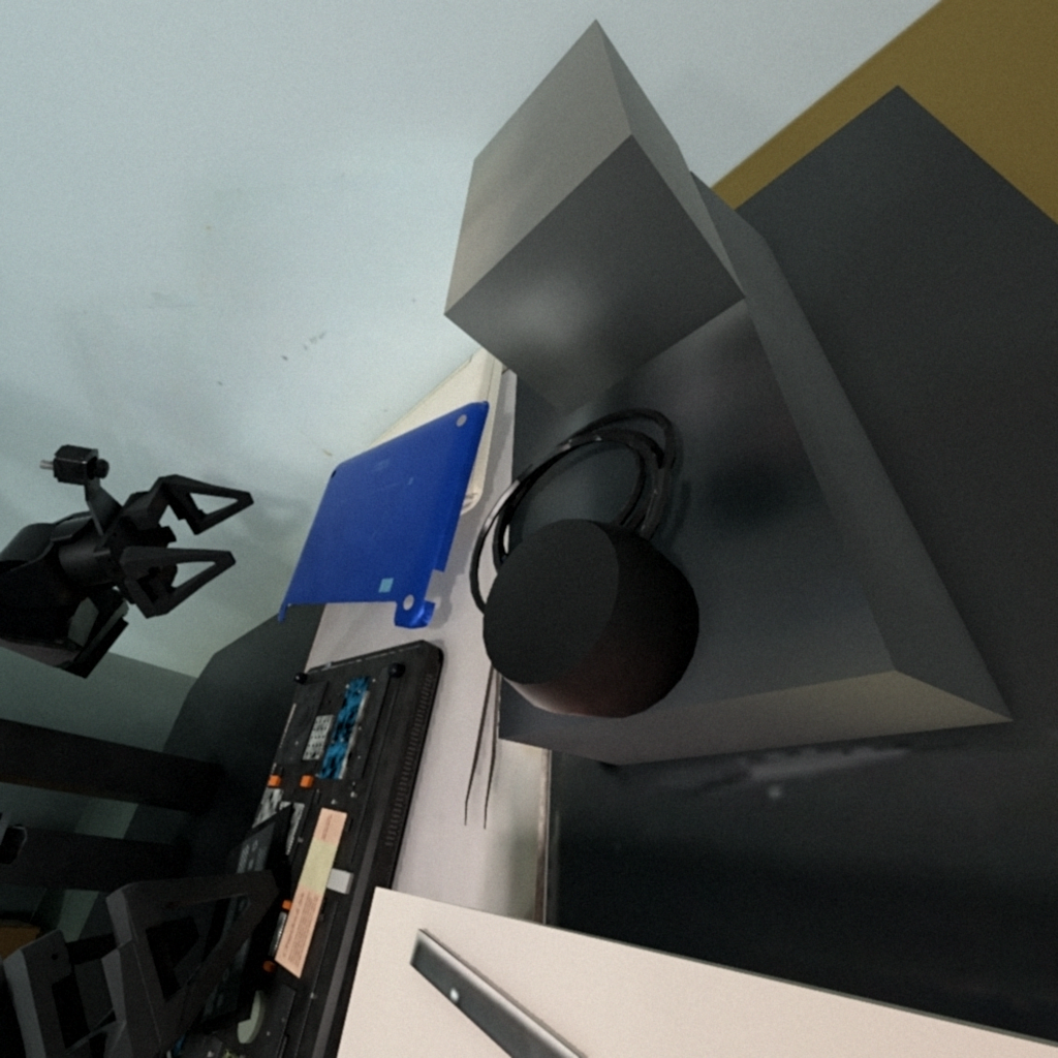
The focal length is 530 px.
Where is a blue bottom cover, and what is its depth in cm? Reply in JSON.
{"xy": [364, 506], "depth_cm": 46.4}
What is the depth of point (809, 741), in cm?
17.2
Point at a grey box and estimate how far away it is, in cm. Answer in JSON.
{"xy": [531, 280], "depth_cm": 20.7}
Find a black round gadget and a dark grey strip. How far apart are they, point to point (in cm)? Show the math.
Black round gadget: at (558, 605), depth ≈ 15.4 cm
Dark grey strip: at (515, 1028), depth ≈ 12.3 cm
Offset across the image ≈ 9.4 cm
Depth offset = 15.4 − 12.3 = 3.1 cm
Distance = √(offset across the image² + depth offset²) = √(9.4² + 3.1²) = 9.9 cm
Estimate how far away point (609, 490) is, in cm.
21.6
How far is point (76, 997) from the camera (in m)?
0.29
